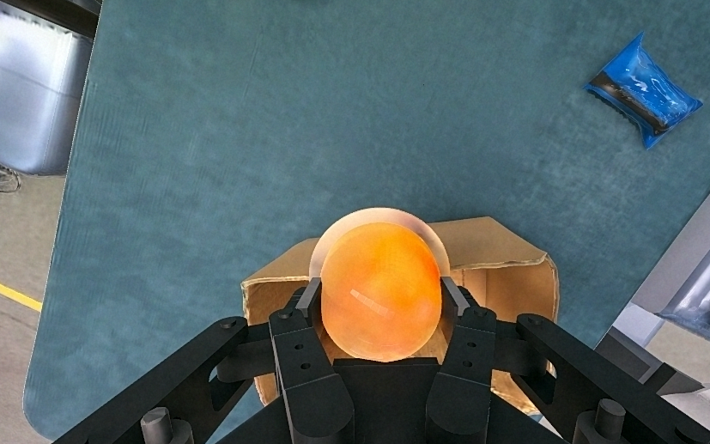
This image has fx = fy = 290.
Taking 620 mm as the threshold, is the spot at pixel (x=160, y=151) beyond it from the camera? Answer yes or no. No
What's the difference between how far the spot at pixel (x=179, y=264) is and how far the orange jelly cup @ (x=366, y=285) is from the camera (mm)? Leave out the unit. 290
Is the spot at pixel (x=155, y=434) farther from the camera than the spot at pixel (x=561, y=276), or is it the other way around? spot at pixel (x=561, y=276)
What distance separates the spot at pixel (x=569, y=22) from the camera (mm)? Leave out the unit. 296
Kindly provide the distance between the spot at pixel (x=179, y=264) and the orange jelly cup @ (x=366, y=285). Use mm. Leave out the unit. 374
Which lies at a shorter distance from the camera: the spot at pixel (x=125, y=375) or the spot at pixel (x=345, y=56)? spot at pixel (x=345, y=56)
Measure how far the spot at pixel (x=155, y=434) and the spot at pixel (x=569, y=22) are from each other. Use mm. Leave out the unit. 436
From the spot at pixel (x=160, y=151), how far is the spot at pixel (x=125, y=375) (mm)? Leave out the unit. 339
